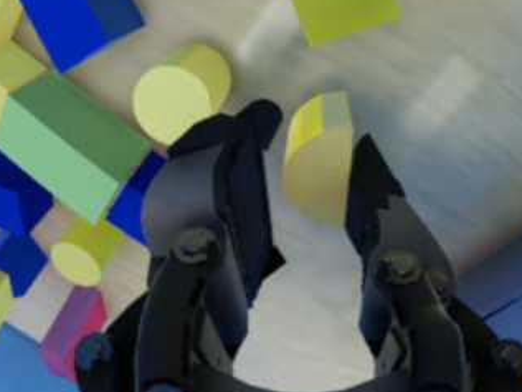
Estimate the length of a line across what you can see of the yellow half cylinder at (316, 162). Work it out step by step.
True size ≈ 4.2 cm
Edge pixels: (311, 219), (324, 94)
Apparent size = √((324 - 311)² + (219 - 94)²) = 126 px
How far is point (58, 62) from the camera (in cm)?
12.5
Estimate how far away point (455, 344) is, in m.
0.06
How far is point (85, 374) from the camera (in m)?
0.07
